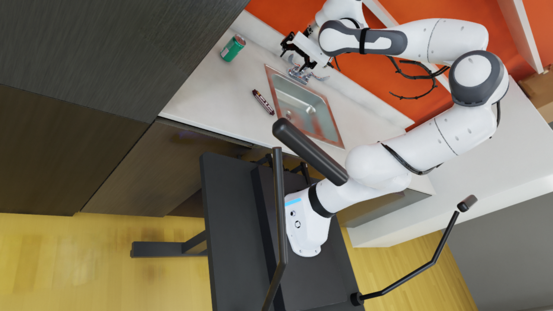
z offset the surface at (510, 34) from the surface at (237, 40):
680 mm
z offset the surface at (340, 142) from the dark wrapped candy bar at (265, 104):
361 mm
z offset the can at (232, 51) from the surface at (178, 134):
222 mm
